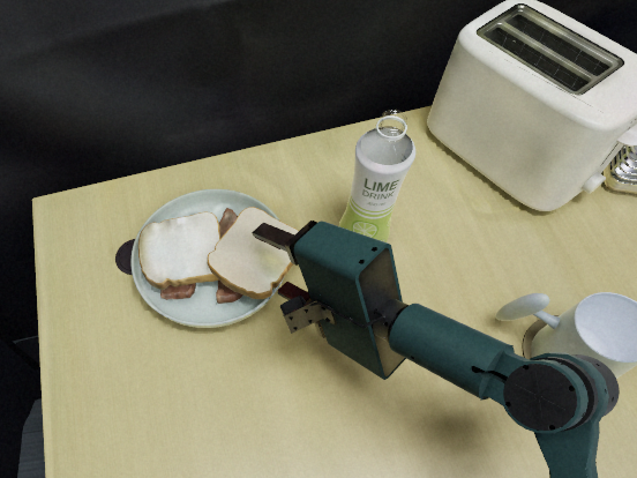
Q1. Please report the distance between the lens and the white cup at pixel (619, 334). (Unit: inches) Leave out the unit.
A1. 25.6

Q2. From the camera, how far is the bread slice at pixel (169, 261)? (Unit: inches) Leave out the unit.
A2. 25.9

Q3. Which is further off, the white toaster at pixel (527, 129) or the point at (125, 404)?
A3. white toaster at pixel (527, 129)

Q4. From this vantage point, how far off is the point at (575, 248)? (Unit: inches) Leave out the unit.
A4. 29.8

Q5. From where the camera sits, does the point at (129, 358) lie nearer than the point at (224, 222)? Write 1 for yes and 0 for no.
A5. 1

